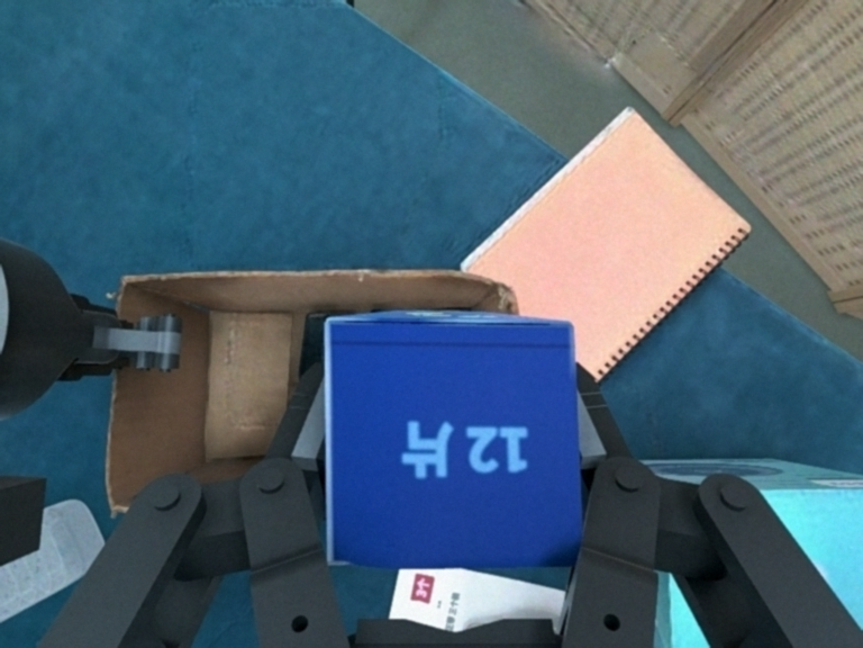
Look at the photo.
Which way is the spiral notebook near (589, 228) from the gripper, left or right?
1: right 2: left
1: right
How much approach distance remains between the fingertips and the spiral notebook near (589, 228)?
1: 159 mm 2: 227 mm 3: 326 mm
3: 326 mm
